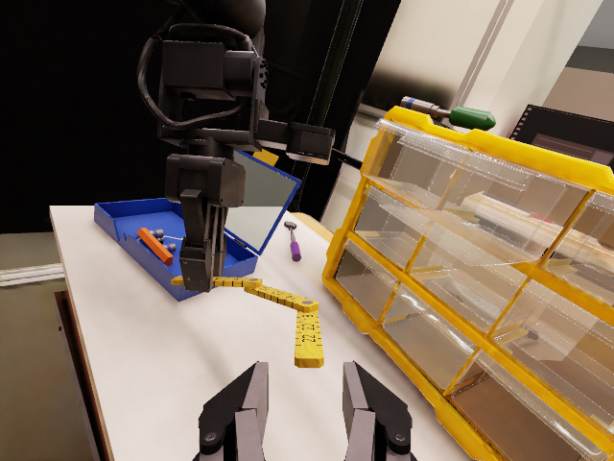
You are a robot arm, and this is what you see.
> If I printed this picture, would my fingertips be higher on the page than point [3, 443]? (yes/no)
Yes.
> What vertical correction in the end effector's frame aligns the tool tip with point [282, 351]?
The up/down offset of point [282, 351] from the tool axis, in the tool frame, is 91 millimetres down.
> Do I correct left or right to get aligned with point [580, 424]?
Point [580, 424]? right.
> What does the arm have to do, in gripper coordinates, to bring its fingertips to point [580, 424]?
It's 240 millimetres to the right, 97 millimetres down and 96 millimetres forward.
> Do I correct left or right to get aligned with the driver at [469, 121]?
The driver at [469, 121]? right.
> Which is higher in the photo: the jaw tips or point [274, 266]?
Point [274, 266] is higher in the photo.
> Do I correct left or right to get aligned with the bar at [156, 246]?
The bar at [156, 246]? left.
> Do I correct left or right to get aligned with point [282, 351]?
Point [282, 351]? left.
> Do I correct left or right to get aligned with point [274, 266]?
Point [274, 266]? left.
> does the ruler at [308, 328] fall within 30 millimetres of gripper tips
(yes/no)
no
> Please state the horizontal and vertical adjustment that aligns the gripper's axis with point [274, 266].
To center point [274, 266] on the tool axis, the gripper moves 59 millimetres to the left and 21 millimetres down.
